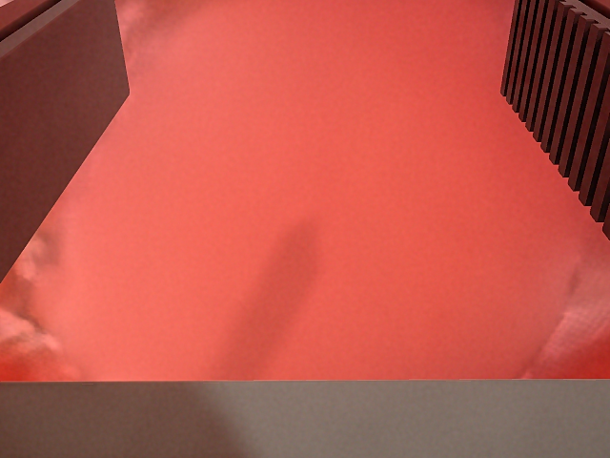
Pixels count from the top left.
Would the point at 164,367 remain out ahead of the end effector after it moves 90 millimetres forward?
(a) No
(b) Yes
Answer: (a) No
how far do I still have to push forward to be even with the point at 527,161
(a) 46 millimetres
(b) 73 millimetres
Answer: (a) 46 millimetres
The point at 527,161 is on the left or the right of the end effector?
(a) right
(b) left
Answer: (a) right
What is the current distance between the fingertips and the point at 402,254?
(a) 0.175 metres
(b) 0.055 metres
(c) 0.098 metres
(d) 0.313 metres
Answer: (c) 0.098 metres
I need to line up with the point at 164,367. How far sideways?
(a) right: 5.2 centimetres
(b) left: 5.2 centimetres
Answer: (b) left: 5.2 centimetres
